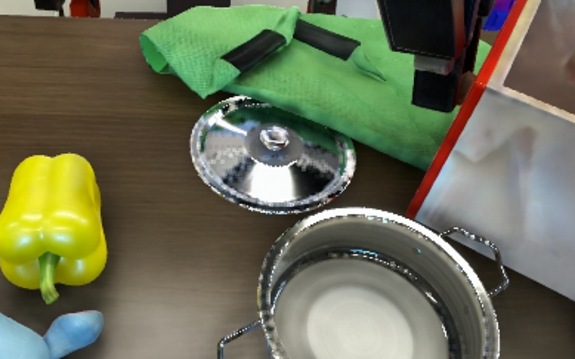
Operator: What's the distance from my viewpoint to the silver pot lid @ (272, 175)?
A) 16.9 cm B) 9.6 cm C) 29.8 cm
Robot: C
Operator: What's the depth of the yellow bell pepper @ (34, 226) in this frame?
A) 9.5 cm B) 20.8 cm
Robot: B
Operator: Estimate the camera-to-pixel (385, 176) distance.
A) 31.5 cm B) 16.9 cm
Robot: A
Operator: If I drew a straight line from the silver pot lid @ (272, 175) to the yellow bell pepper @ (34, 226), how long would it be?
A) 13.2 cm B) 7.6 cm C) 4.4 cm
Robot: A
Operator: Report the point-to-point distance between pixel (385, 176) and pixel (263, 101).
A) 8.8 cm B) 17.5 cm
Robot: A
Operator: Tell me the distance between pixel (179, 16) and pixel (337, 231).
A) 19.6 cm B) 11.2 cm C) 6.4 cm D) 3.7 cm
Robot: A
